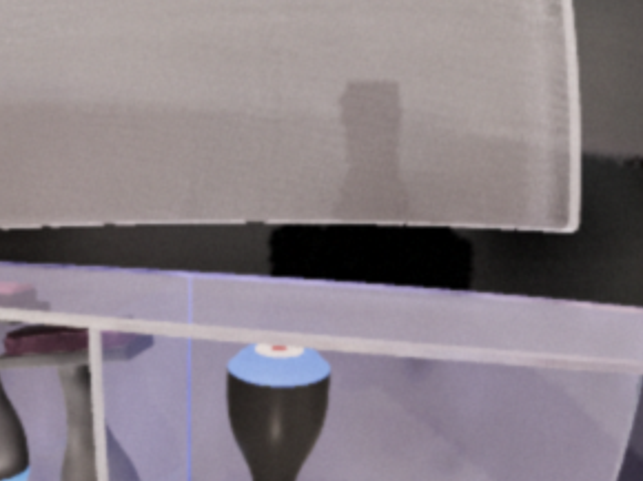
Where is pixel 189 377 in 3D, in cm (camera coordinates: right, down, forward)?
(-3.3, 3.4, 13.8)

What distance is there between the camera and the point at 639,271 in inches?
5.11

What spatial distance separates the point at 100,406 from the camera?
0.085 m

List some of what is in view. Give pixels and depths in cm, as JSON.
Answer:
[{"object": "black stamp", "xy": [267, 400], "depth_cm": 11.3}]

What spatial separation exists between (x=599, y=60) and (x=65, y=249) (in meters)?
0.144

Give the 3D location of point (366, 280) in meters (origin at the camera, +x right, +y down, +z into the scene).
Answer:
(0.011, 0.009, 0.135)

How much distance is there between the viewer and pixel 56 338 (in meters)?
0.123

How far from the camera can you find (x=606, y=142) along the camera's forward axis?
0.419 ft

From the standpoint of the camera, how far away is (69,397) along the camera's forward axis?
0.126m

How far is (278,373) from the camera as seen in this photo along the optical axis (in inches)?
4.49

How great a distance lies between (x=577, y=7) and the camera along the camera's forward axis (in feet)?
0.410

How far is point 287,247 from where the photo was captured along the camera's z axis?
13.6cm
